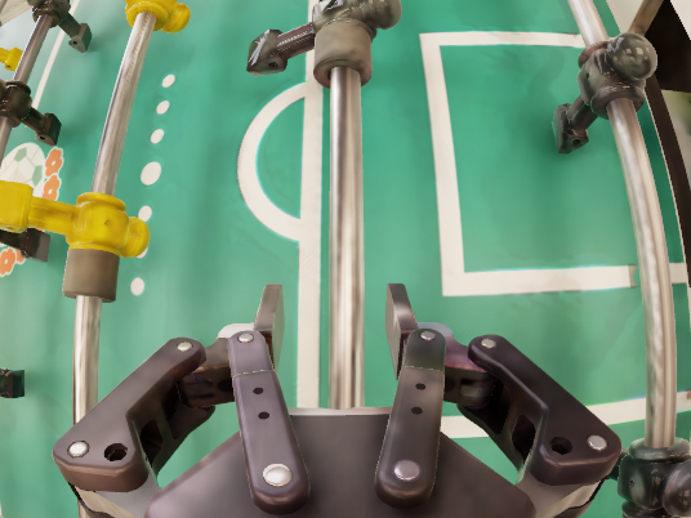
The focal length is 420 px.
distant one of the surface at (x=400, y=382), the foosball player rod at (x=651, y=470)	the foosball player rod at (x=651, y=470)
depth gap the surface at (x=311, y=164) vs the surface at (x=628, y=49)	13.3 centimetres
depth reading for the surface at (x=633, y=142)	17.0 centimetres
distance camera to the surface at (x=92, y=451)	7.7 centimetres
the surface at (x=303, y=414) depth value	10.0 centimetres
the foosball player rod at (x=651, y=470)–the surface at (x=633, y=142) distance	15.3 centimetres
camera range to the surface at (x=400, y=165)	27.7 centimetres
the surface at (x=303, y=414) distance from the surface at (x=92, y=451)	5.3 centimetres
